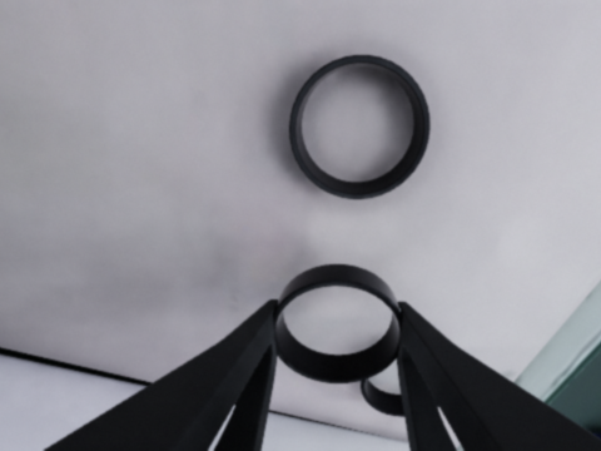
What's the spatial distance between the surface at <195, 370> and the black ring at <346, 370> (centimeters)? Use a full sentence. The direct distance between the surface at <195, 370> and the black ring at <346, 370> works out to 6.4cm.
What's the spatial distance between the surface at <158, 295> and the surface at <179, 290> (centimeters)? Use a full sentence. The direct distance between the surface at <158, 295> and the surface at <179, 290> works out to 1.0cm.
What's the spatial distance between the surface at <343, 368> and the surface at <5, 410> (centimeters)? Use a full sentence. The direct distance between the surface at <343, 368> and the surface at <5, 410> works out to 14.6cm.
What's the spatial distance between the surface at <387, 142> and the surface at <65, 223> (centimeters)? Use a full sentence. The direct distance between the surface at <387, 142> and the surface at <65, 223> works out to 12.7cm.
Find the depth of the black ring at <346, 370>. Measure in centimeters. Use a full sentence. Along the camera's viewing axis, the black ring at <346, 370> is 11.5cm out.
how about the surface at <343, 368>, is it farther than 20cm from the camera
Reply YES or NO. NO.
